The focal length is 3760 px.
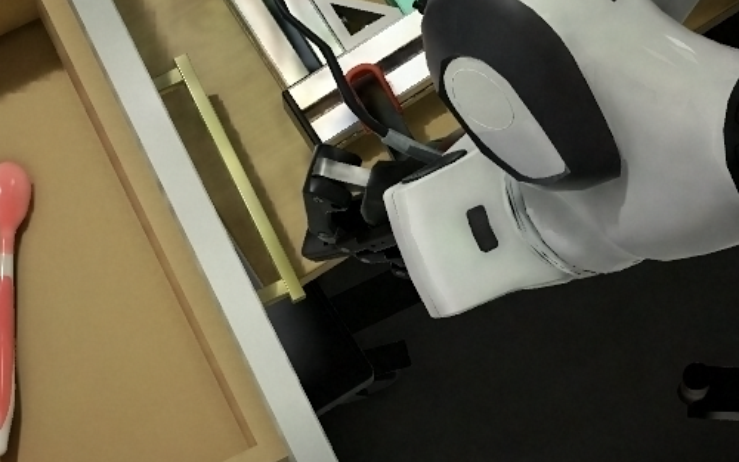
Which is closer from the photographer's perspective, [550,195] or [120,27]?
[550,195]

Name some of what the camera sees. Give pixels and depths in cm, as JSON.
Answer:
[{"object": "pink baby spoon", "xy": [0, 374], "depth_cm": 204.1}]

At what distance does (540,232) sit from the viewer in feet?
5.561

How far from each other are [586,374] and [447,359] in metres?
0.103

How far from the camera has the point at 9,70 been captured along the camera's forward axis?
2.090m

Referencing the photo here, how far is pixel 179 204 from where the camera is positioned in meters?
1.925

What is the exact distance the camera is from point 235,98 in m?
2.084

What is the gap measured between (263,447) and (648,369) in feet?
2.862

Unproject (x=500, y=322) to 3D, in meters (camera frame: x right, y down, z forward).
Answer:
(0.097, 0.068, 2.784)

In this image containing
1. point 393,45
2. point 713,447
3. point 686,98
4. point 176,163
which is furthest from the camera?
point 713,447

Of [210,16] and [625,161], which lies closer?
[625,161]

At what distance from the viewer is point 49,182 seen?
81.80 inches

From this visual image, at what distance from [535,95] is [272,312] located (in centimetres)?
107.6

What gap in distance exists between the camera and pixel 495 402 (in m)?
2.772

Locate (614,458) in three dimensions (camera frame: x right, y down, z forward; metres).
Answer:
(0.180, 0.167, 2.765)

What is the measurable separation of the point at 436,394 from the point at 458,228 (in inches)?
42.67

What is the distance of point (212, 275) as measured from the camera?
1.917 meters

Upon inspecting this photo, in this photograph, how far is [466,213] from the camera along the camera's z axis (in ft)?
5.569
